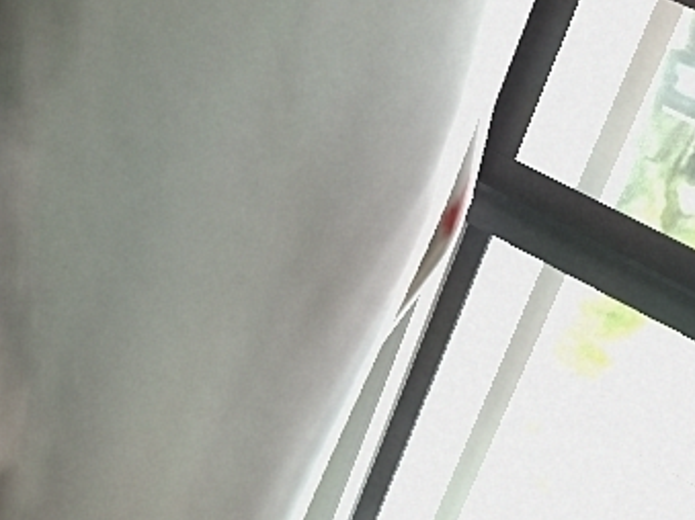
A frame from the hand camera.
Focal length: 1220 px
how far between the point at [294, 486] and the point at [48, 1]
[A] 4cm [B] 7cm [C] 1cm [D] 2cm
A

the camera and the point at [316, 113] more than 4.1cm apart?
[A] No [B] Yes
B

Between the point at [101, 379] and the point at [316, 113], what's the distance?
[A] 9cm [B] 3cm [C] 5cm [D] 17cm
B

